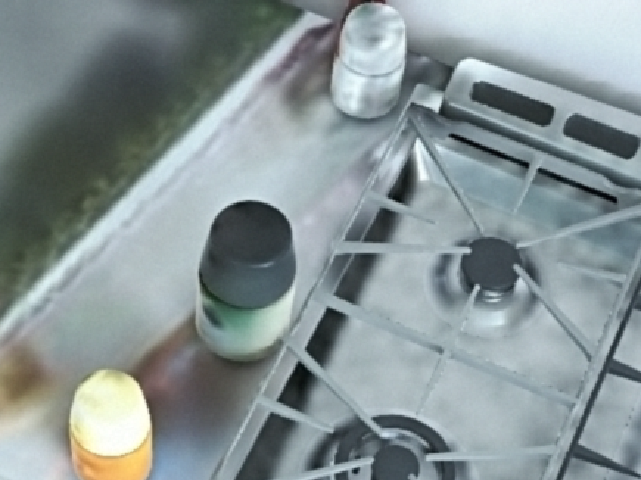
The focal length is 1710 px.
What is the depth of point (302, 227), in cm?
170.7
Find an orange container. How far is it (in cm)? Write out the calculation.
Location: (121, 442)
Endpoints: (69, 432), (151, 432)
Size in pixels = 151 - 69 = 82 px
Real size ≈ 7.2 cm
Distance = focal length * real size / size in pixels = 1710 * 7.2 / 82 = 150.1 cm
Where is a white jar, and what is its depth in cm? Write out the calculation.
Location: (376, 58)
Endpoints: (334, 55), (405, 65)
Size in pixels = sqrt((405 - 334)^2 + (65 - 55)^2) = 72 px
Real size ≈ 7.2 cm
Distance = focal length * real size / size in pixels = 1710 * 7.2 / 72 = 171.0 cm
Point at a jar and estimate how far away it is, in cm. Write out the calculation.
Location: (260, 239)
Endpoints: (199, 277), (296, 283)
Size in pixels = sqrt((296 - 199)^2 + (283 - 277)^2) = 97 px
Real size ≈ 8.8 cm
Distance = focal length * real size / size in pixels = 1710 * 8.8 / 97 = 155.1 cm
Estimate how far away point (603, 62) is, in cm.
171.7
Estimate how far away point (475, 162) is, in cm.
176.1
